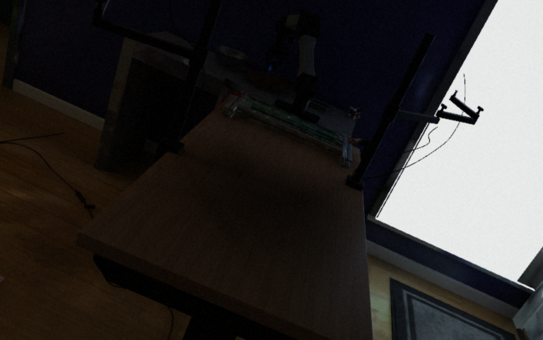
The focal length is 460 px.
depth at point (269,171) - 143cm
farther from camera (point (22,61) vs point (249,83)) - Point (22,61)
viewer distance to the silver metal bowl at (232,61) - 238cm
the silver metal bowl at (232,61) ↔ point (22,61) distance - 149cm
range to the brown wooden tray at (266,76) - 246cm
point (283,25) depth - 222cm
